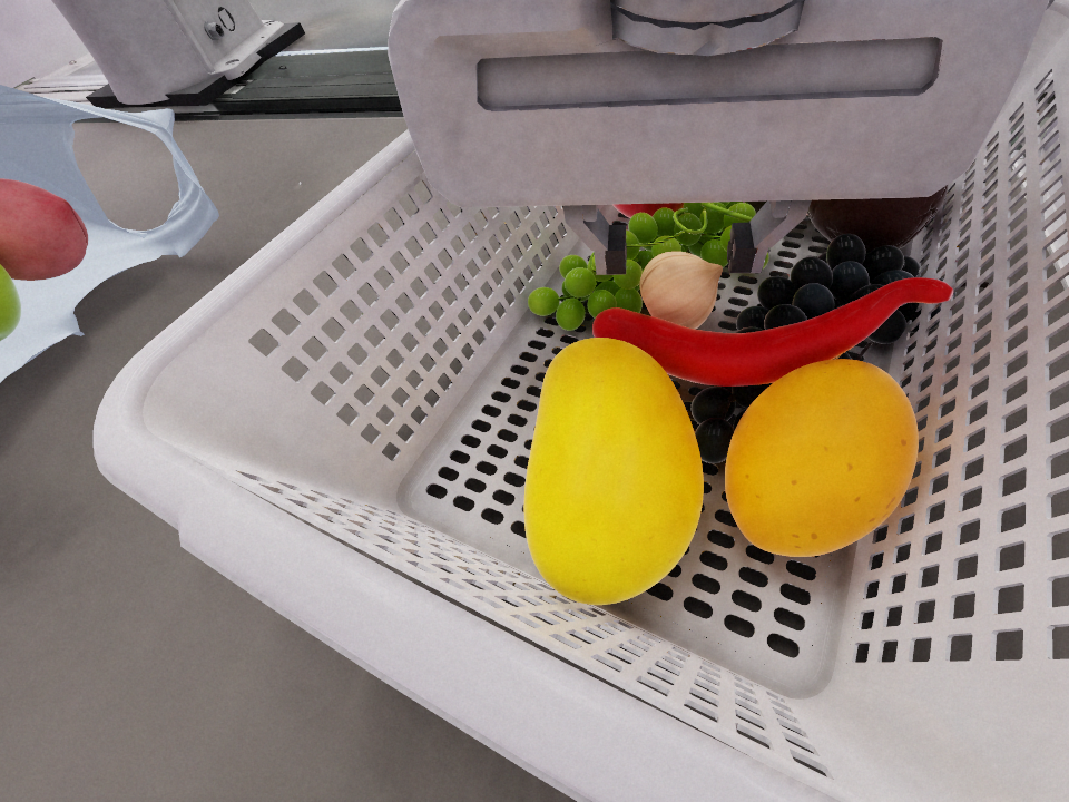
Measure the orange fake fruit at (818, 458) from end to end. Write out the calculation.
True size ≈ 6.7 cm
Opposite edges: (728, 504), (913, 411)
Apparent size = √((913 - 728)² + (504 - 411)²) = 207 px
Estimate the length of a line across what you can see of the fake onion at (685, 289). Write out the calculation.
True size ≈ 3.9 cm
Opposite edges: (641, 275), (715, 299)
Apparent size = √((715 - 641)² + (299 - 275)²) = 78 px
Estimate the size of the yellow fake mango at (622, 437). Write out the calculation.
True size ≈ 9.8 cm
Opposite edges: (595, 604), (637, 347)
Apparent size = √((637 - 595)² + (604 - 347)²) = 260 px
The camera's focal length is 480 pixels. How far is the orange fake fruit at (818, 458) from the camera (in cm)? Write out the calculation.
Distance = focal length × true size / apparent size = 480 × 6.7 / 207 = 15.5 cm
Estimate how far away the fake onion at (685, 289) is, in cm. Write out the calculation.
Distance = focal length × true size / apparent size = 480 × 3.9 / 78 = 24.0 cm
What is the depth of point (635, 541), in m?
0.149
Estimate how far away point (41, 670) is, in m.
0.205
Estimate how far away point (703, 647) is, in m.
0.173
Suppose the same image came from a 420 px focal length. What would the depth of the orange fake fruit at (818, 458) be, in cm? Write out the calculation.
Distance = focal length × true size / apparent size = 420 × 6.7 / 207 = 13.6 cm
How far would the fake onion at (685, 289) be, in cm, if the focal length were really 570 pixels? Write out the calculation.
Distance = focal length × true size / apparent size = 570 × 3.9 / 78 = 28.5 cm
